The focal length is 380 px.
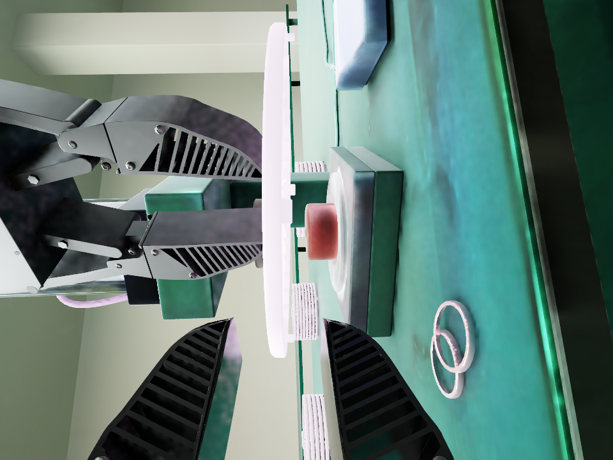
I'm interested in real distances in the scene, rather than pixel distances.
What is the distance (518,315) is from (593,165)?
1.157 metres

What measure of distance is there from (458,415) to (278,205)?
14.2 centimetres

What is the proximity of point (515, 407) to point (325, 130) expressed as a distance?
58.4 cm

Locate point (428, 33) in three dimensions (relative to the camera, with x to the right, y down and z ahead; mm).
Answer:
(64, -103, 202)

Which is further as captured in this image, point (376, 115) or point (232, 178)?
point (376, 115)

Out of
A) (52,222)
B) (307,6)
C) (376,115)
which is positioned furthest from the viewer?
(307,6)

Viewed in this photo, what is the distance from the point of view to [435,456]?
8.2cm

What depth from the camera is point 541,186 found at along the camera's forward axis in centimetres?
12.6

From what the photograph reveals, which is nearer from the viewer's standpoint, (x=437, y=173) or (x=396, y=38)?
(x=437, y=173)

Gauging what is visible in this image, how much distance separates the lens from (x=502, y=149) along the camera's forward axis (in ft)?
0.454

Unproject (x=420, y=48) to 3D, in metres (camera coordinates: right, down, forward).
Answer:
(0.063, -0.101, 0.215)

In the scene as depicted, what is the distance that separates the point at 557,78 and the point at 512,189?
0.042m

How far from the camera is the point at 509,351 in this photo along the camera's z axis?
0.138 metres

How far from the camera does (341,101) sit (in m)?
0.493

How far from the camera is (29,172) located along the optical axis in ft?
0.499

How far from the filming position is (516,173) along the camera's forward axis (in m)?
0.131

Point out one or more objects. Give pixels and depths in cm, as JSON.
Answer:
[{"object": "pink fan grille", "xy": [277, 297], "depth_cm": 11.6}, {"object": "angular box", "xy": [372, 22], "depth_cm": 26.1}, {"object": "press machine", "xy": [361, 248], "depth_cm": 26.0}, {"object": "pale pink ring", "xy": [456, 304], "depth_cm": 17.1}]

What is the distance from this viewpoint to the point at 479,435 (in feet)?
0.527
